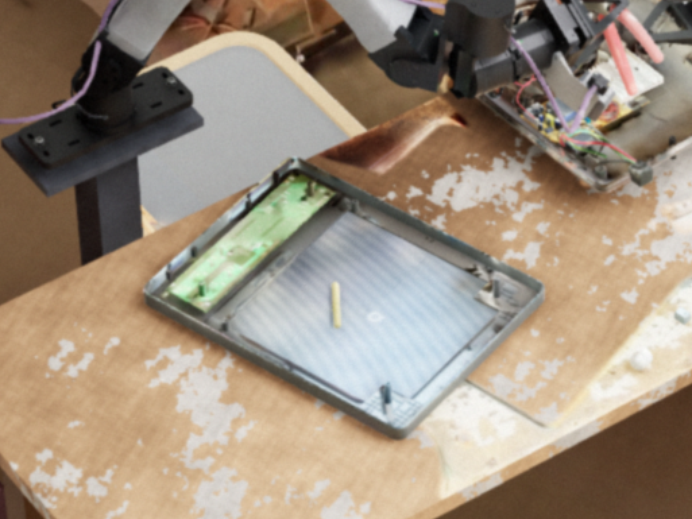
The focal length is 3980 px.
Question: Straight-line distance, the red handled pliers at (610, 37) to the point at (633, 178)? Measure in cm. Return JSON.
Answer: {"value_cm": 16}

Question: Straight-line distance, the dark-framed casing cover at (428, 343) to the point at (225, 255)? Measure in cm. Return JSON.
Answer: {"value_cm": 25}

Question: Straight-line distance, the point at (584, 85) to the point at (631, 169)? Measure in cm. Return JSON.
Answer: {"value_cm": 16}

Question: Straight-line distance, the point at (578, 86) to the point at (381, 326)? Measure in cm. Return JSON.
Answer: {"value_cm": 34}

